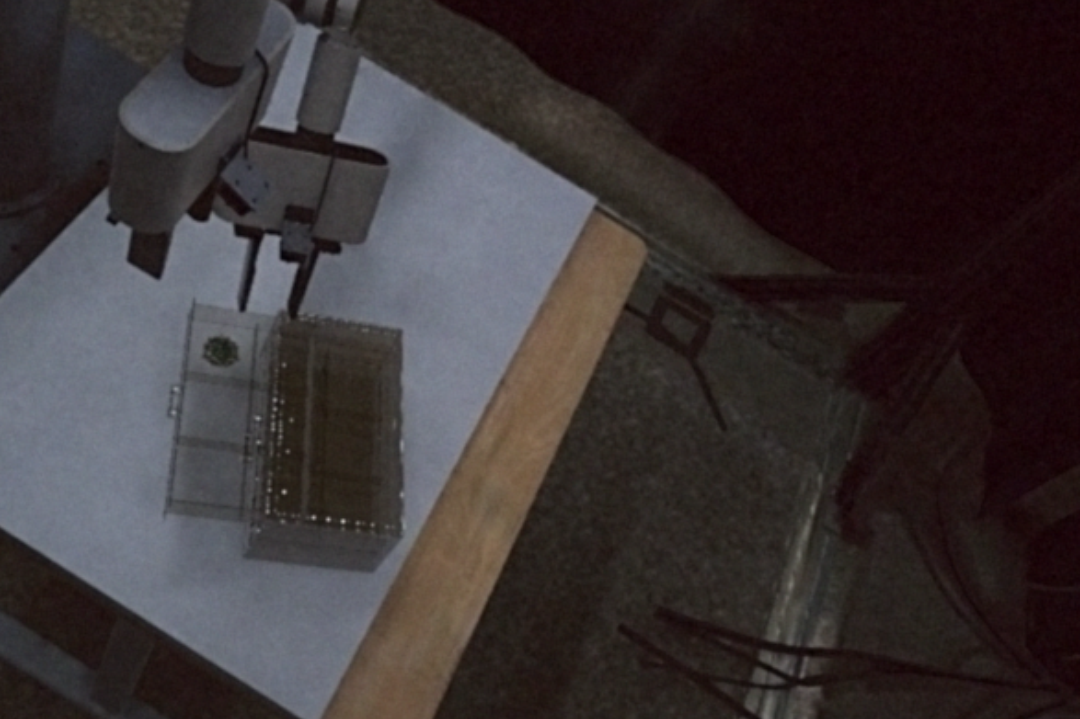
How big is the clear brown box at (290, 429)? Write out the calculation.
Physical size ≈ 24.9 cm
Opposite edges: (275, 562), (304, 312)
Size in pixels = sqrt((304 - 275)^2 + (562 - 312)^2) = 252 px
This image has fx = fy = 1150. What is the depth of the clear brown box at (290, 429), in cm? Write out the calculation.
Depth = focal length * physical size / size in pixels = 1150 * 24.9 / 252 = 113.6 cm
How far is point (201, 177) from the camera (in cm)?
70.3
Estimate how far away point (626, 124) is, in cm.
256.0
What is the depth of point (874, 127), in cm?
221.8
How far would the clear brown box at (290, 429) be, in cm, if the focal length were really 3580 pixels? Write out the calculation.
Depth = focal length * physical size / size in pixels = 3580 * 24.9 / 252 = 353.7 cm
